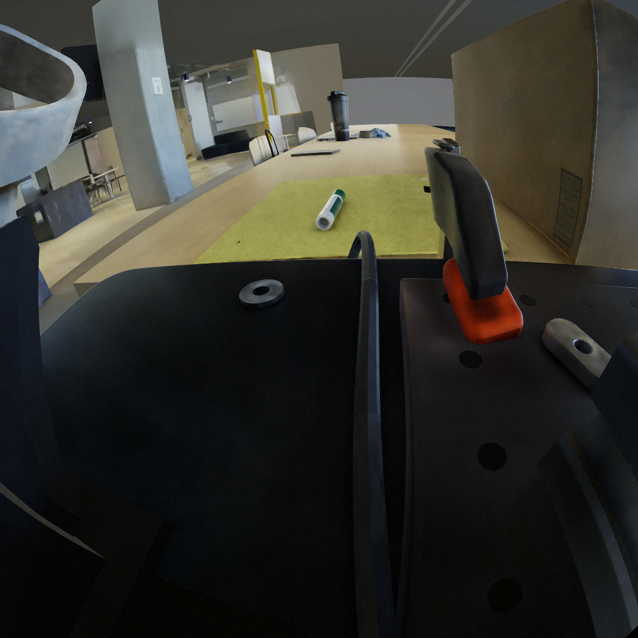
Q: I'd like the distance from the camera to pixel <240, 409>. Answer in inches.
A: Approx. 3.1 inches
Q: Based on this photo, what's the distance between pixel <387, 346> and the washer at <266, 299>, in inches?
A: Approx. 1.9 inches
Q: Looking at this photo, what's the depth of the marker at <328, 211>, in inches?
A: Approx. 13.0 inches
